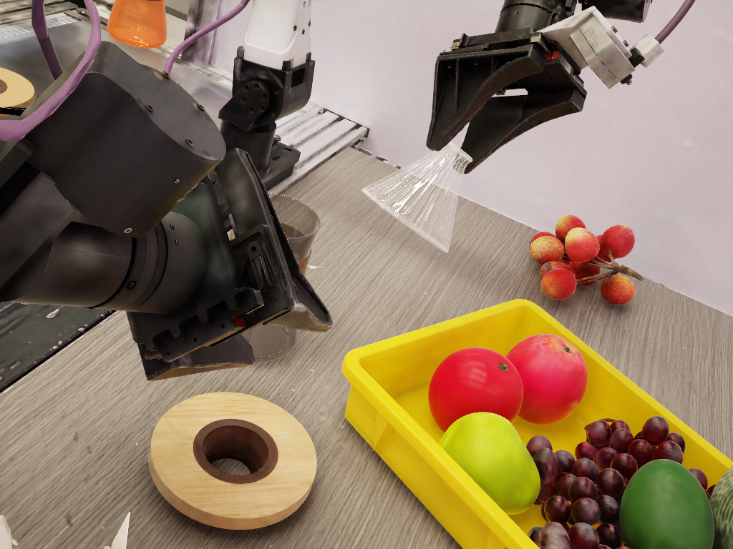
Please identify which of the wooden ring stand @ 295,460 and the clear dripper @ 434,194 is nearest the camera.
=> wooden ring stand
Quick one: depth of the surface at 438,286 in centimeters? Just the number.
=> 89
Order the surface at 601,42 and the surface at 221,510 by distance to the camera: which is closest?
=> surface at 221,510
